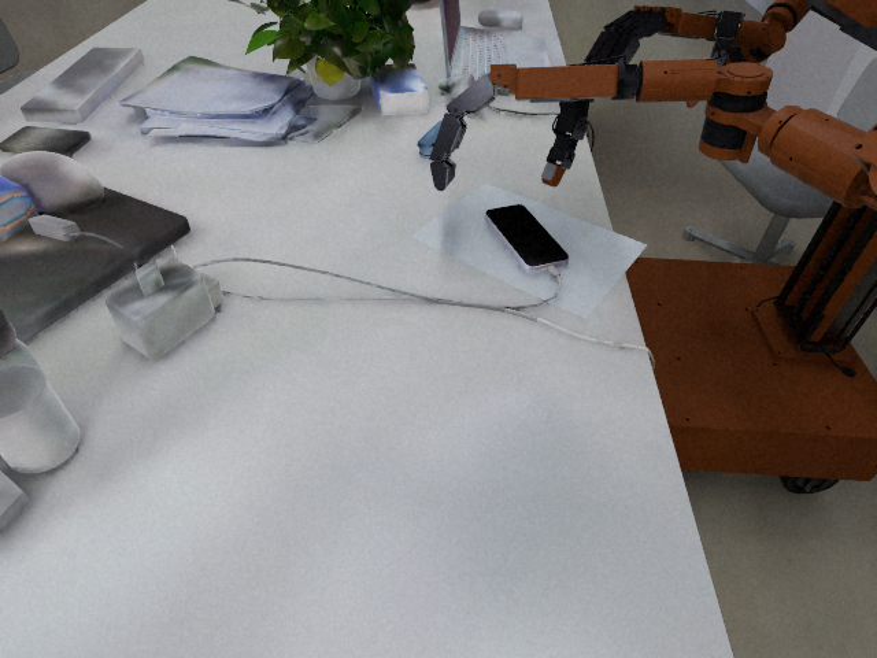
- Which is nearer to the camera, would you say: the green potted plant or the white power adapter block?
- the white power adapter block
- Does a 6 centimetres opening suffice to grasp the white power adapter block across its width?
- no
- How far from the camera would you say the black rectangular slab is?
- ~86.6 centimetres
- What is the distance between the camera and the white paper sheet near (589,285)?
- ~80.7 centimetres
